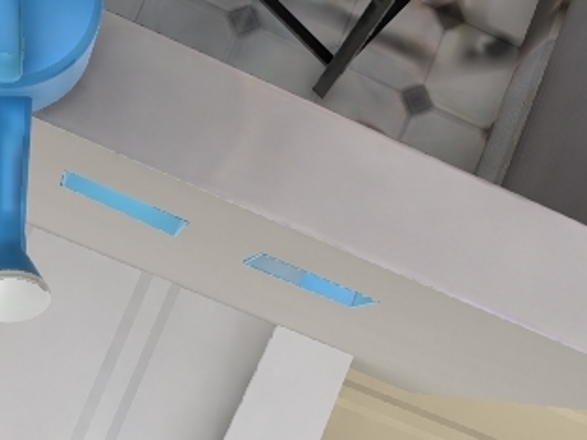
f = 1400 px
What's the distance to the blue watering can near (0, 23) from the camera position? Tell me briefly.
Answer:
Roughly 0.9 metres.
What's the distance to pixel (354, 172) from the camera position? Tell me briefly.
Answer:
Roughly 1.1 metres.
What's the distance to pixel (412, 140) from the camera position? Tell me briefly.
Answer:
Roughly 2.0 metres.
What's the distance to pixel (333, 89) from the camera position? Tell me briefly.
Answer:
Roughly 2.0 metres.
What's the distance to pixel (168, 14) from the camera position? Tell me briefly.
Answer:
Roughly 2.0 metres.
